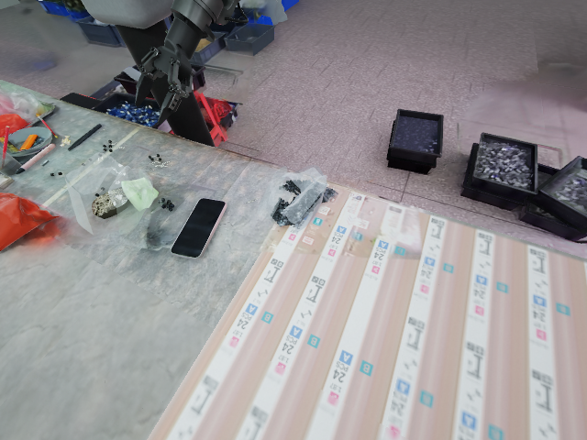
Depth estimate for point (21,124), please. Report lengths in inches. Round it. Leave out the unit. Answer: 34
Can you measure point (21,124) to the grey dish seen at (17,143)? Report lengths in inches. Round it. Leave out the unit. Answer: 3
Depth-wise, how much farther is the grey dish seen at (17,143) than point (526,245)? Report lengths in inches. Round it. Leave out the unit. Answer: 12
is point (184,77) nearer to camera compared to the clear bag seen at (116,180) Answer: Yes
Can you tell me which is farther away, point (297,355) or the phone seen at (202,214)? Answer: phone seen at (202,214)
Give the depth of point (326,345) relative to the camera. Report lengths in inches. Round it. Leave out the unit. Answer: 18
Say how far the clear bag seen at (116,180) is from the phone seen at (202,214). Report lengths in inches. Round it. Leave out the unit. Answer: 8
Range to point (406,289)? Report lengths in inches. Round it. Leave out the unit. Answer: 19
